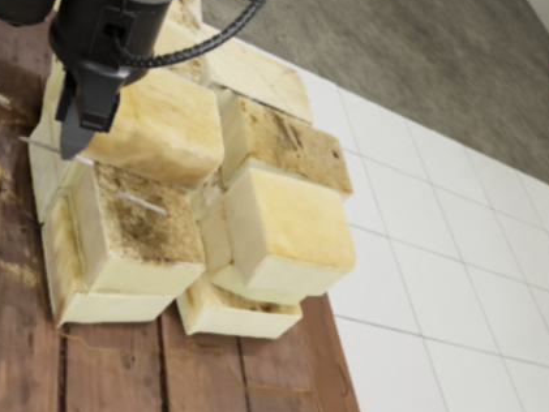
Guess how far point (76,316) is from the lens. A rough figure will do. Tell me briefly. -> Point (76,316) lies at roughly 0.63 m from the camera.
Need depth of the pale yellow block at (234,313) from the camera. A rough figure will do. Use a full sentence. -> Relative to the camera, the pale yellow block at (234,313) sits at a depth of 0.71 m.
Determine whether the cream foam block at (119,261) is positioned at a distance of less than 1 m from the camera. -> yes
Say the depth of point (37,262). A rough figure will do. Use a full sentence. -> From where the picture was taken, point (37,262) is about 0.66 m away.
